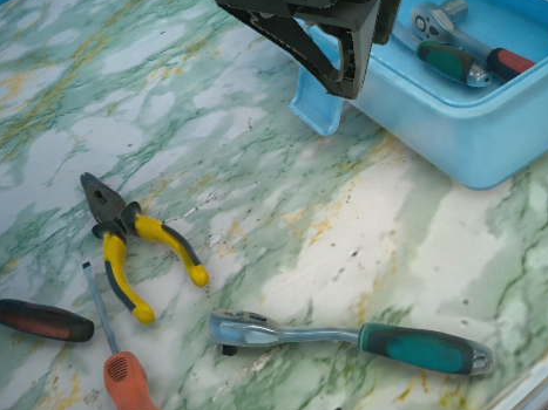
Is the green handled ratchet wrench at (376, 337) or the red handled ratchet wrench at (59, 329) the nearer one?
The green handled ratchet wrench is the nearer one.

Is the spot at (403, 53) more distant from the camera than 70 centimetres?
no

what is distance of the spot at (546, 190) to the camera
44.0 centimetres.

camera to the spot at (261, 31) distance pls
Depth: 31.8 centimetres.

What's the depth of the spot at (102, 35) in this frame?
72.5 centimetres, roughly.

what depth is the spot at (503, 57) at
49.3 centimetres or so.

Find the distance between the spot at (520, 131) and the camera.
Its depth is about 43.0 centimetres.

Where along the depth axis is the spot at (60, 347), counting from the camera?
46.7 centimetres from the camera.

